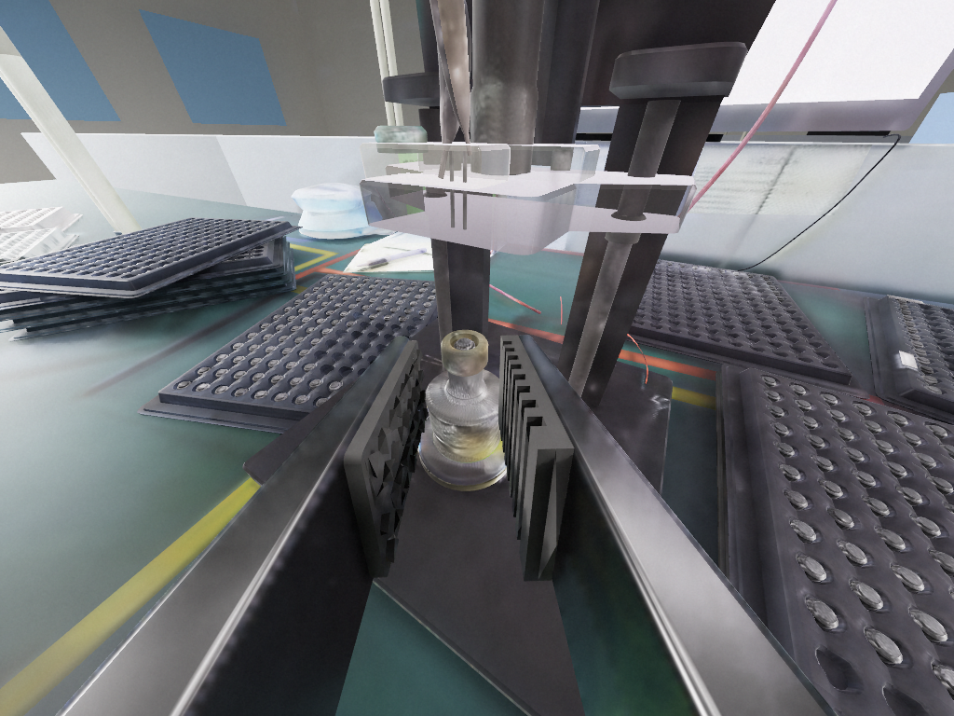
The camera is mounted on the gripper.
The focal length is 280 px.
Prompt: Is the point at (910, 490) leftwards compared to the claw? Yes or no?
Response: No.

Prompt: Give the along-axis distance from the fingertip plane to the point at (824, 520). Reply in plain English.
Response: Estimated 3 centimetres.

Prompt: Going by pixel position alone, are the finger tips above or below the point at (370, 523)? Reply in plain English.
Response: The finger tips appear above the point at (370, 523) in the photo.

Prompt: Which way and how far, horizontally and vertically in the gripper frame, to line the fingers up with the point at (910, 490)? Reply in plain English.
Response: The sideways and vertical offset from the gripper's axis to the point at (910, 490) is 25 centimetres to the right and 10 centimetres down.

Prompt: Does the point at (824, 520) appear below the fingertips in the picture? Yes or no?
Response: Yes.

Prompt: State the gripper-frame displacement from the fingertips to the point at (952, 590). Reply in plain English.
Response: Head 22 centimetres to the right, 12 centimetres down and 1 centimetre forward.

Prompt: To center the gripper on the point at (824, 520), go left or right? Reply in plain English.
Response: Right for the point at (824, 520).

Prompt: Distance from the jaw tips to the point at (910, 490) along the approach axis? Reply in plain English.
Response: Roughly 5 centimetres.

